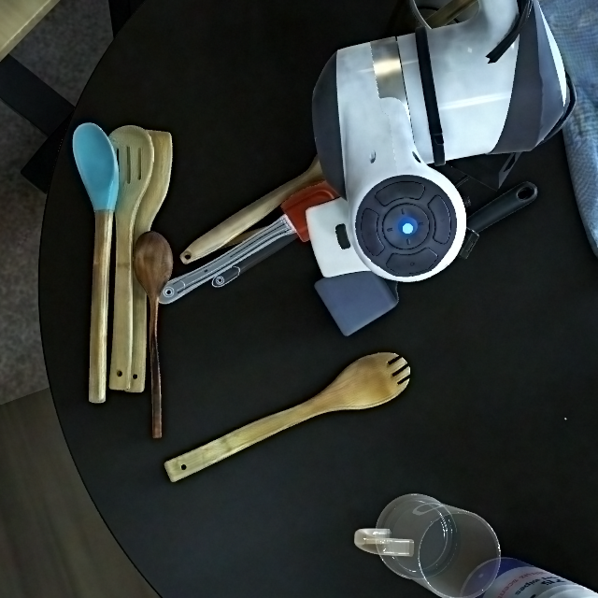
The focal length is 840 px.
Prompt: Tell me how far into the scene the blue-headed spoon @ x=101, y=183 sits, measured from the camera.
Response: 936 millimeters

Prompt: What's the range from the camera to the red kitchen utensil @ x=290, y=206?
Response: 959 millimeters

Prompt: What's the distance from my viewpoint to the slotted wooden spoon @ x=122, y=354?
Response: 916 millimeters

Prompt: Let me check the distance from the wooden utensil @ x=376, y=389 to the red kitchen utensil @ x=290, y=206.
Response: 232 millimeters

Prompt: Straight-line distance, the point at x=194, y=581 to the brown spoon @ x=153, y=256?
Response: 357 millimeters

Prompt: Report the depth value at the clear mug @ x=440, y=562.
Response: 935 millimeters

Prompt: How far from the camera would you say the point at x=191, y=506 is?
Response: 920 millimeters

Prompt: Please report the distance between the lens and the wooden utensil @ x=376, y=389.
Response: 966 millimeters

